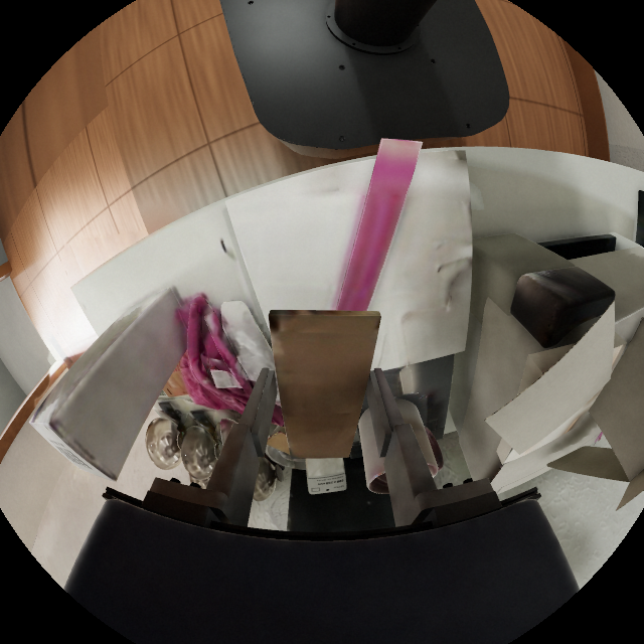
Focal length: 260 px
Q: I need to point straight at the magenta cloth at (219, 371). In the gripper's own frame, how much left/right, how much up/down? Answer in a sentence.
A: The alignment correction needed for the magenta cloth at (219, 371) in the gripper's frame is 4.7 in to the left and 3.0 in down.
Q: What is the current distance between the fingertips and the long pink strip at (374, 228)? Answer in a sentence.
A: Distance from the claw tips to the long pink strip at (374, 228) is estimated at 4.8 in.
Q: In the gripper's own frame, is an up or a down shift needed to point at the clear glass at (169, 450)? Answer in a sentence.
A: In the end effector's frame, the vertical direction toward the clear glass at (169, 450) is down.
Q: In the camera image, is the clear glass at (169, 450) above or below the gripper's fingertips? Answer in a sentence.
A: In the camera image, the clear glass at (169, 450) is below the gripper's fingertips.
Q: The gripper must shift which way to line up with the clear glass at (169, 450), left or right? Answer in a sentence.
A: For alignment with the clear glass at (169, 450), the direction of travel is left.
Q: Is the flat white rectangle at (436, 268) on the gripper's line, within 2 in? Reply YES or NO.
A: NO.
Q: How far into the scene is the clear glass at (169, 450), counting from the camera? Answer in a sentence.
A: In this image, the depth of the clear glass at (169, 450) is roughly 13.6 in.
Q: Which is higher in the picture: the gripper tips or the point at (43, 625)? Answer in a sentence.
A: The gripper tips are higher in the picture.
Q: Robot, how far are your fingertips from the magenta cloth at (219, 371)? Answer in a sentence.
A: The straight-line distance between the gripper tips and the magenta cloth is 7.1 in.
